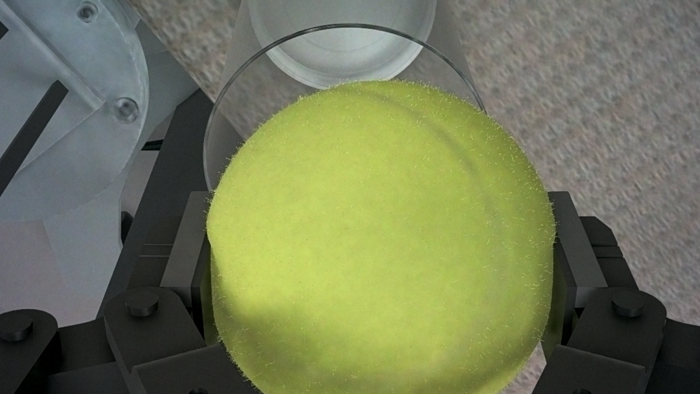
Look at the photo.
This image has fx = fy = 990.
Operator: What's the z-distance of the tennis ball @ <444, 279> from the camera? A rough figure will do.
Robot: 0.16m
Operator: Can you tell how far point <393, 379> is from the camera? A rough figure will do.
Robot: 0.16m
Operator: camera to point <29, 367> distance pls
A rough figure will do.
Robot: 0.14m
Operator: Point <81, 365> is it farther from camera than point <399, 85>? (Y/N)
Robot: N
